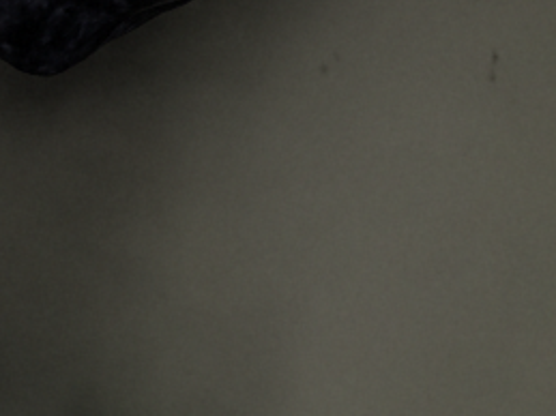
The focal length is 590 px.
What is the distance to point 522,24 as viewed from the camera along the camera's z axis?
0.218 m

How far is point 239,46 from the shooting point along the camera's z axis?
7.93 inches

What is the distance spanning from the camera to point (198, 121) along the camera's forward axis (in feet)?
0.651

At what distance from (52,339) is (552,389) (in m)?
0.166

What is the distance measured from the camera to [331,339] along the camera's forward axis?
0.670ft

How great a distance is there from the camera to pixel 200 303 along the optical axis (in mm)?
197

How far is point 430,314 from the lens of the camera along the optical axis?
0.689 feet

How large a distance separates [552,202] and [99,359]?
0.158 meters

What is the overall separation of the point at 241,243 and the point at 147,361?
0.168 ft

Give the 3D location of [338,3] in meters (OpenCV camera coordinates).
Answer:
(0.018, -0.068, 0.207)

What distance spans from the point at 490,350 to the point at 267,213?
0.086 meters

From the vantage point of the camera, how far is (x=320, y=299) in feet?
0.669

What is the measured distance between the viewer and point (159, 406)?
19.3cm

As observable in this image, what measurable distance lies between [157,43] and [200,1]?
20 millimetres

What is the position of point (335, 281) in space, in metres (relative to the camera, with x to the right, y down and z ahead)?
(0.017, 0.025, 0.205)

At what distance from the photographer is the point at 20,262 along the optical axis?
18.6cm

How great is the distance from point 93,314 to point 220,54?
9.7 centimetres

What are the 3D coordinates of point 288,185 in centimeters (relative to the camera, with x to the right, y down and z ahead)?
(0.2, -0.7, 20.3)
